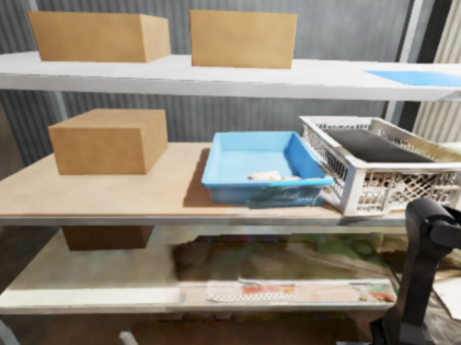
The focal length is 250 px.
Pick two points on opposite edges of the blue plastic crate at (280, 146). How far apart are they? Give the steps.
True size ≈ 32.8 cm
Opposite edges: (206, 167), (325, 168)
Size in pixels = √((325 − 206)² + (168 − 167)²) = 119 px
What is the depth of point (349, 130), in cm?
96.6
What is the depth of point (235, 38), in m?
0.67
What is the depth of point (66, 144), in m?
0.78
